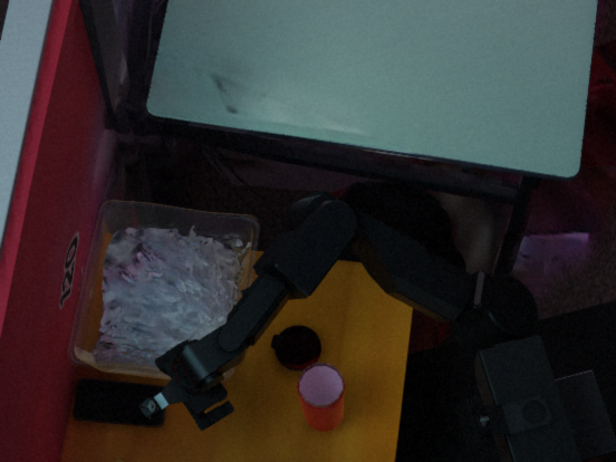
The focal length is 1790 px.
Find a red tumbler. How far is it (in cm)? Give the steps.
Position in the image: (317, 382)
Edge pixels: (299, 397), (343, 397)
Apparent size = 343 - 299 = 44 px
Real size ≈ 7.6 cm
Depth = focal length * real size / apparent size = 1790 * 7.6 / 44 = 309.2 cm
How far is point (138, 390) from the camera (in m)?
3.24
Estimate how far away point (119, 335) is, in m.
3.21
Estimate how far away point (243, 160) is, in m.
3.86
